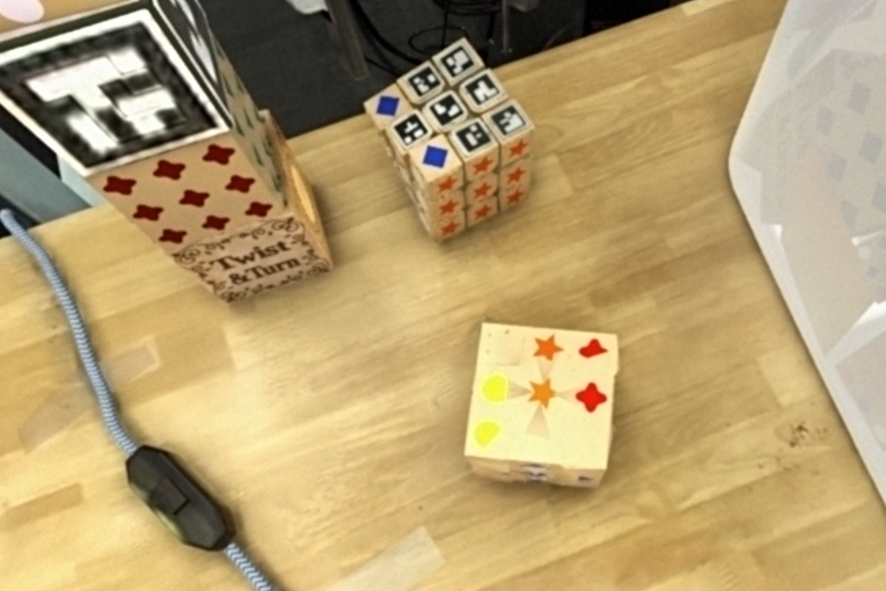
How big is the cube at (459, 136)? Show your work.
Actual span ≈ 7.6 cm
Edge pixels: (423, 63), (497, 211)
Span in pixels = √((497 − 423)² + (211 − 63)²) = 165 px
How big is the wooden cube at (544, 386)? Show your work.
Actual span ≈ 6.7 cm
Edge pixels: (536, 482), (549, 329)
Span in pixels = √((549 − 536)² + (482 − 329)²) = 154 px
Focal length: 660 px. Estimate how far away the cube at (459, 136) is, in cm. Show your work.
Depth = focal length × actual span / span in pixels = 660 × 7.6 / 165 = 30.4 cm
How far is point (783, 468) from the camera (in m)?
0.303
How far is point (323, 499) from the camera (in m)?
0.309
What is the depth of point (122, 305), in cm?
34.1
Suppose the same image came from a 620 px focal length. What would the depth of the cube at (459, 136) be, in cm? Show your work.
Depth = focal length × actual span / span in pixels = 620 × 7.6 / 165 = 28.6 cm
